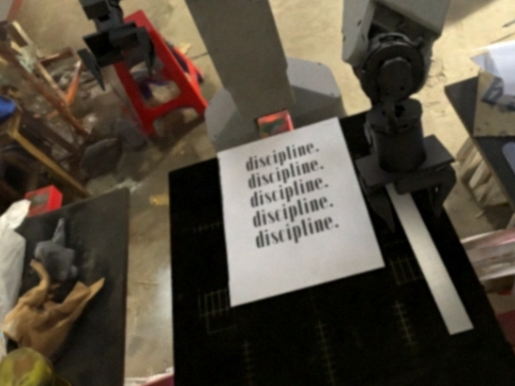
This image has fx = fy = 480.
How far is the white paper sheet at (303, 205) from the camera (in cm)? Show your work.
True size ≈ 21.1 cm
Endpoints: (224, 227), (360, 191)
Size in pixels = √((360 − 224)² + (227 − 191)²) = 141 px
Distance from the camera = focal length × true size / size in pixels = 480 × 21.1 / 141 = 71.8 cm
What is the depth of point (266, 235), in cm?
70.7
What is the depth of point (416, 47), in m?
0.48
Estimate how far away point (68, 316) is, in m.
0.70
